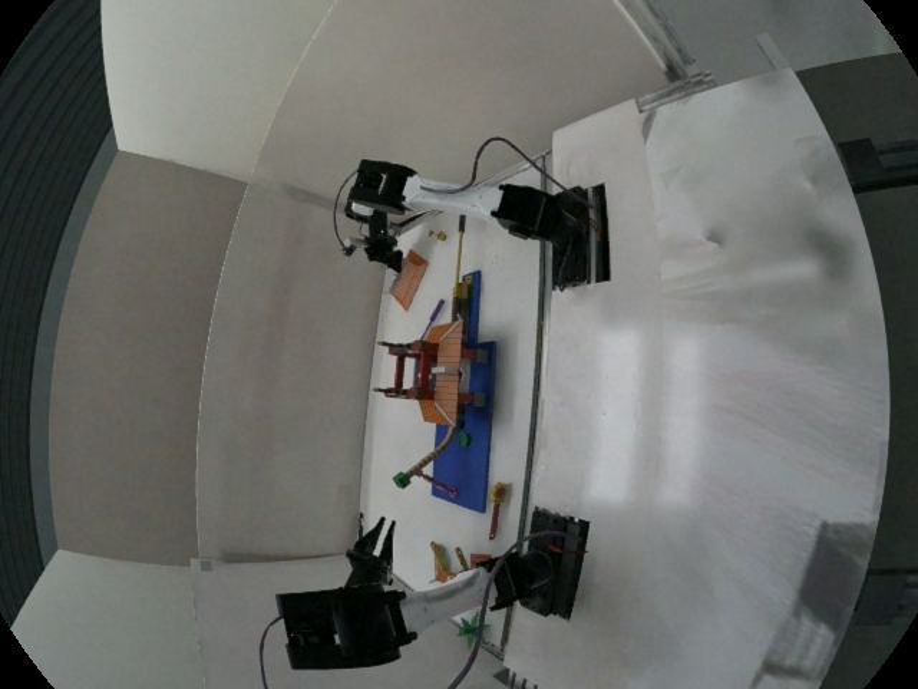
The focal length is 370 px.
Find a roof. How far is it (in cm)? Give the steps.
Position in the image: (403, 283)
Opposite edges: (396, 299), (418, 255)
Apparent span = √((418 - 396)² + (299 - 255)²) = 49 px
True span ≈ 15.9 cm
Depth = focal length × true span / apparent span = 370 × 15.9 / 49 = 120.1 cm
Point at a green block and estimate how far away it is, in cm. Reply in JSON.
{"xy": [403, 477], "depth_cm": 69.5}
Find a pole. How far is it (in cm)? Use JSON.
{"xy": [461, 290], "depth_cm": 84.7}
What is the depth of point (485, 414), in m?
0.76
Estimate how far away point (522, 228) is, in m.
0.58
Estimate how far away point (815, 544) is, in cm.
25.2
